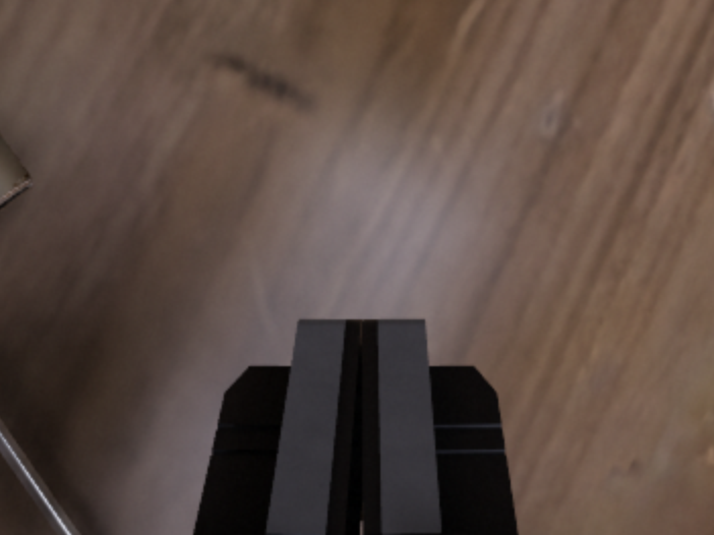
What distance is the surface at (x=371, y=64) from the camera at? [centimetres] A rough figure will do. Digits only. 24
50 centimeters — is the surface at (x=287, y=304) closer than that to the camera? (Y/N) Y.
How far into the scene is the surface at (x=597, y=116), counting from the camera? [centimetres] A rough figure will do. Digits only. 25
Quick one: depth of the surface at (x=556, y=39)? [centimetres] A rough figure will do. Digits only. 25
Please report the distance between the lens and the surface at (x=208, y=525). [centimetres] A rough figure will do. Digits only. 12
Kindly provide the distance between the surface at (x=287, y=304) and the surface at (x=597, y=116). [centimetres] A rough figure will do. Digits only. 7
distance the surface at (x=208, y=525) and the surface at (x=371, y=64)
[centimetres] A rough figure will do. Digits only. 14
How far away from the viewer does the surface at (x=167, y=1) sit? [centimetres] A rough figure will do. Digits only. 23
